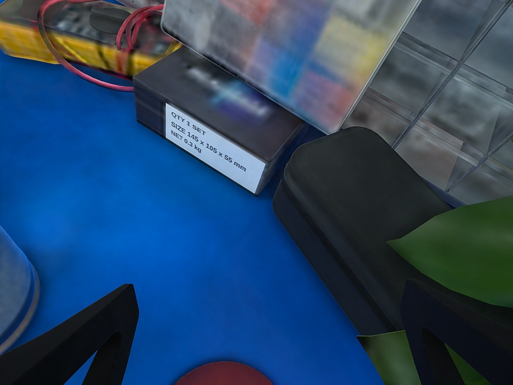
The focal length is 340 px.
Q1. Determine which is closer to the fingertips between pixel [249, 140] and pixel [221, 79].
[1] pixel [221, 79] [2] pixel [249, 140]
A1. [2] pixel [249, 140]

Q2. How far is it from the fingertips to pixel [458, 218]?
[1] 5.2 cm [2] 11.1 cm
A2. [2] 11.1 cm

